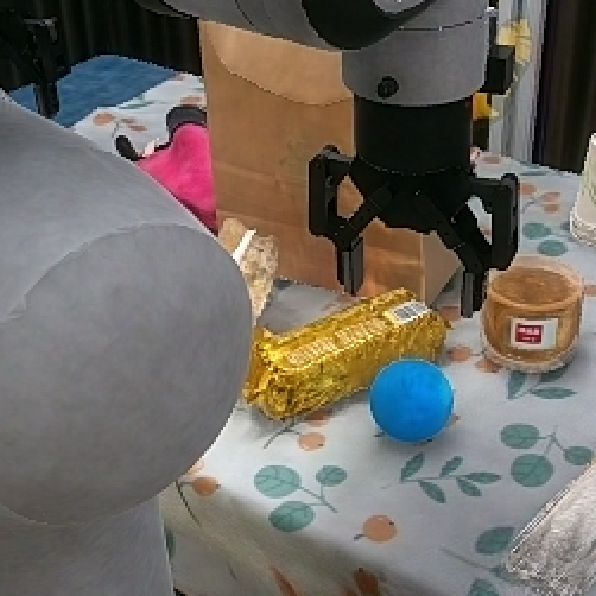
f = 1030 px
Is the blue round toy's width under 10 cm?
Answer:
Yes.
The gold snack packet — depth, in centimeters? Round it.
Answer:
79
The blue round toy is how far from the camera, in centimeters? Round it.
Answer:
75
